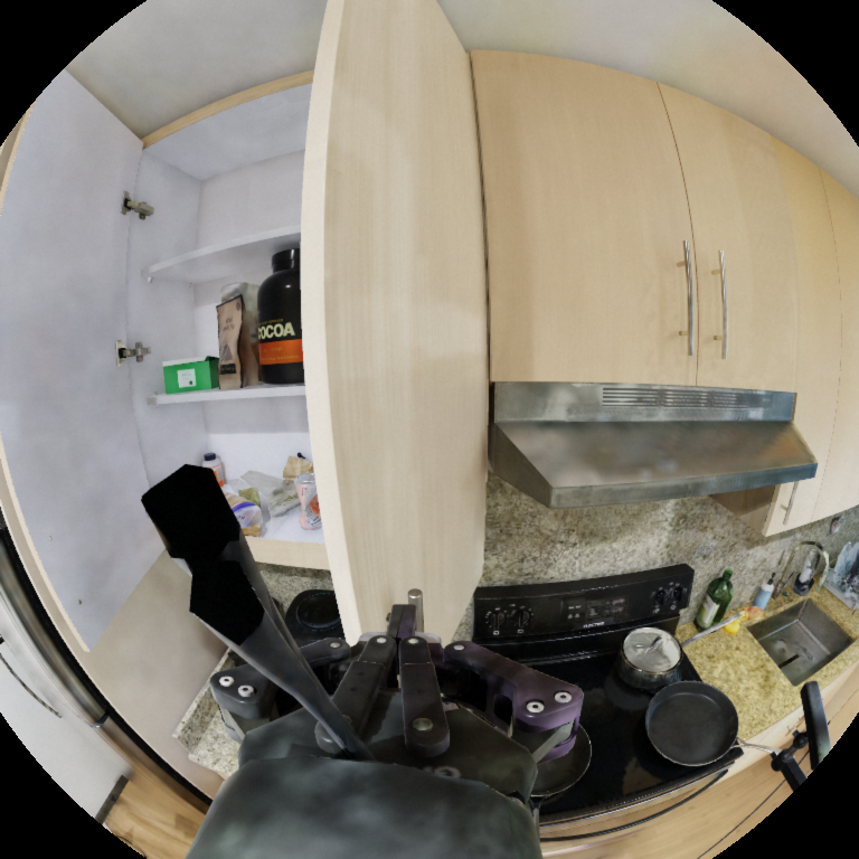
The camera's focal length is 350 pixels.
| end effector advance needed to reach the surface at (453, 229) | 8 inches. |
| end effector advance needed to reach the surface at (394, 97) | 1 inch. |
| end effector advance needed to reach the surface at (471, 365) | 12 inches. |
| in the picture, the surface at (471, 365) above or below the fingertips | Above. |
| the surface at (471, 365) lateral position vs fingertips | 3 inches to the right. |
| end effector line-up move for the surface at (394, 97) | 1 inch to the left and 16 inches up. |
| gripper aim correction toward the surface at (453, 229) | 2 inches to the right and 14 inches up. |
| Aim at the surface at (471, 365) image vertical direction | Up. |
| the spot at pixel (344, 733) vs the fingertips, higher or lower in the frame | Lower. |
